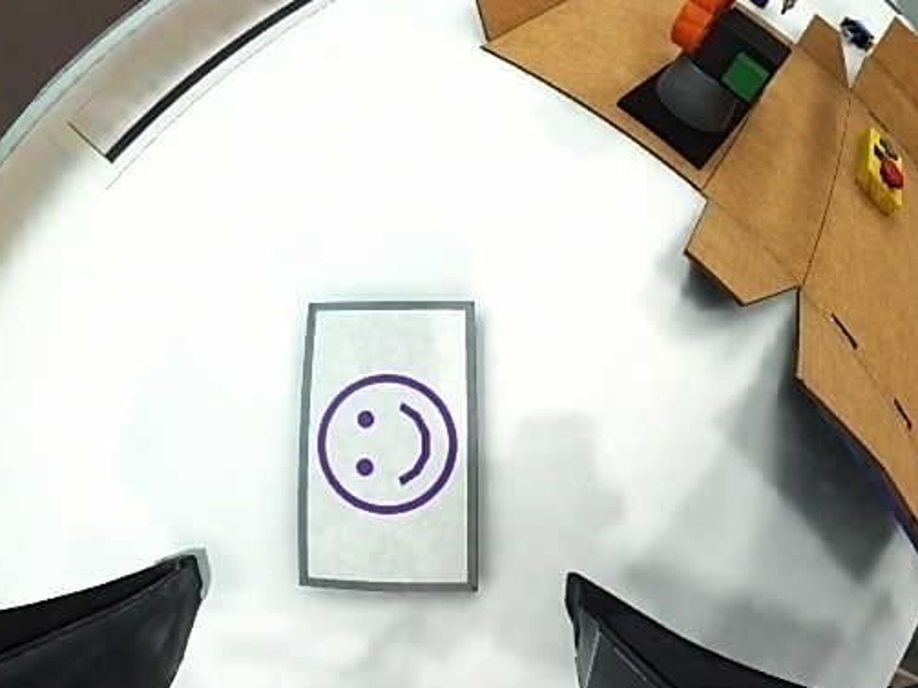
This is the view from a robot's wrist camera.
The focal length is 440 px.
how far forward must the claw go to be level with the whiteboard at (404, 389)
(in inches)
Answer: 2.8 in
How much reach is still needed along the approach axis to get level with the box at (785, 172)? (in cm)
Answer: 12.3 cm
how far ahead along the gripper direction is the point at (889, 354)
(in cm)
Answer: 8.3 cm
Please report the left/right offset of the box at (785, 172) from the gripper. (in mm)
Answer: Right by 213 mm
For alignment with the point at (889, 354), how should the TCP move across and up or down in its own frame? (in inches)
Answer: Right by 10.6 in; up by 1.7 in
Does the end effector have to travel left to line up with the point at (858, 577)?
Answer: Nope
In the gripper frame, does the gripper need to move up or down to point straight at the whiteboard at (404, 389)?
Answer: Up
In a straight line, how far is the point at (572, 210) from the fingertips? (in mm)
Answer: 162 mm
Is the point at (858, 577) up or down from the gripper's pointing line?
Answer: Down
